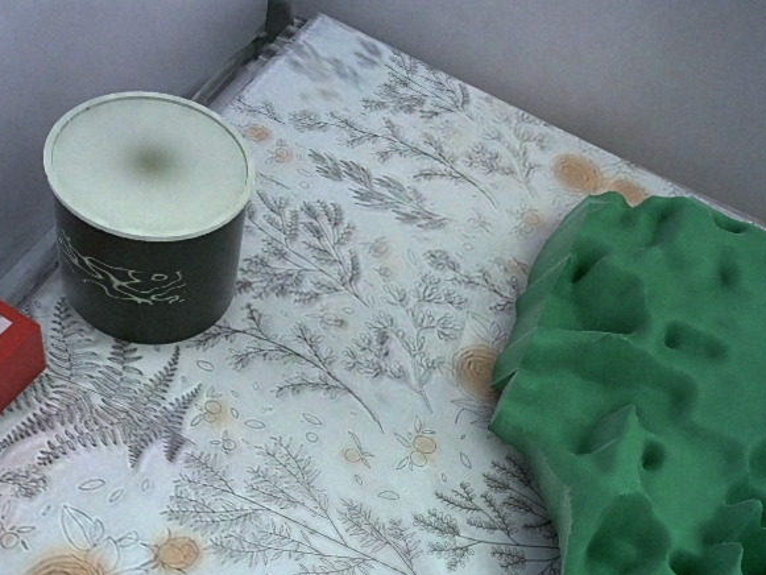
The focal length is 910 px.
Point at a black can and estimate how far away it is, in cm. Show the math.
Pixel: (117, 277)
Opposite edges: (59, 264), (237, 278)
Size in pixels = √((237 - 59)² + (278 - 264)²) = 179 px
Real size ≈ 9.6 cm
Depth = focal length · real size / size in pixels = 910 · 9.6 / 179 = 48.8 cm
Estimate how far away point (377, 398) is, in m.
0.525
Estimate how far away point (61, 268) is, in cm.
50.9
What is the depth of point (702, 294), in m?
0.502
